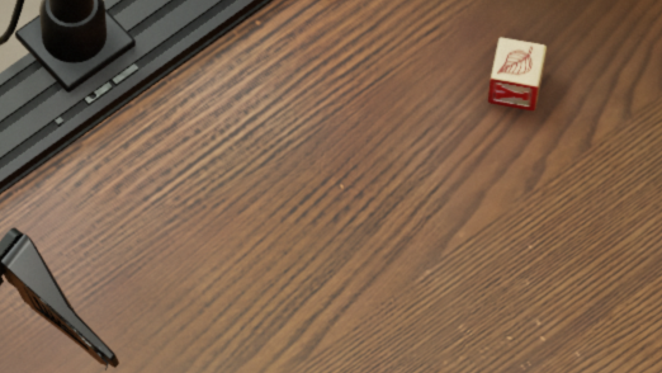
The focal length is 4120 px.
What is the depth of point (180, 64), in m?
2.54
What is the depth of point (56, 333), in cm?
245.8
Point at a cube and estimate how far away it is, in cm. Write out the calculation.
Pixel: (521, 56)
Edge pixels: (510, 106), (523, 40)
Apparent span = √((523 − 510)² + (106 − 40)²) = 67 px
Real span ≈ 4.1 cm
Distance = focal length × real span / apparent span = 4120 × 4.1 / 67 = 252.1 cm
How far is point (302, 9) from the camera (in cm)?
255.9
